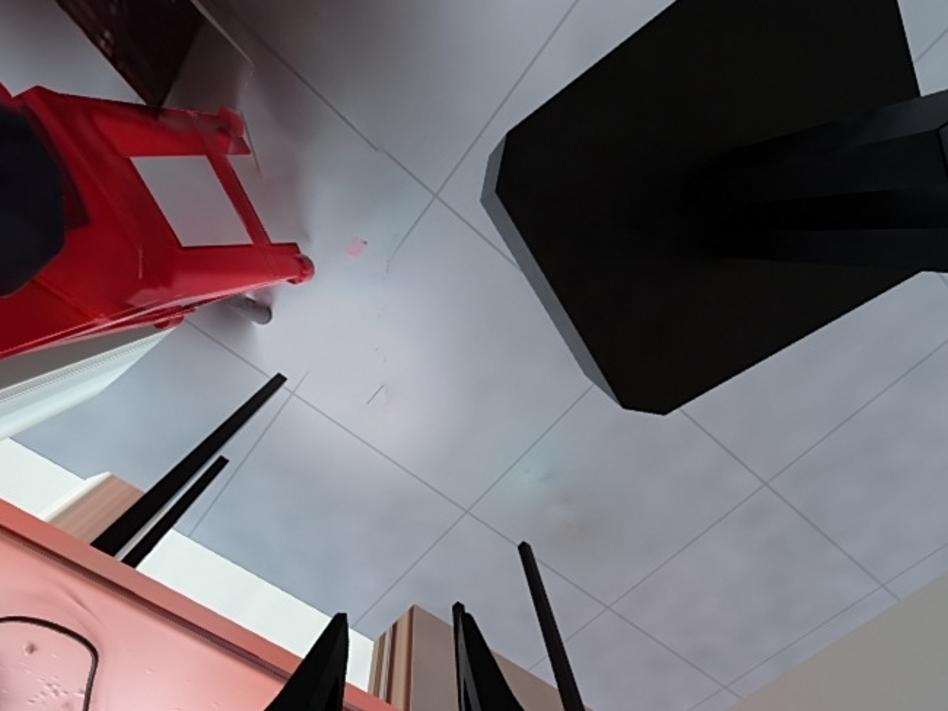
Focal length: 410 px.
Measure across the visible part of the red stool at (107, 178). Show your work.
Actual size ≈ 37.9 cm
Endpoints: (92, 97), (136, 328)
Size in the image = √((136 − 92)² + (328 − 97)²) = 235 px
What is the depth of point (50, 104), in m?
0.476
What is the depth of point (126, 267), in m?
0.532
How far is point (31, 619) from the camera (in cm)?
28.7
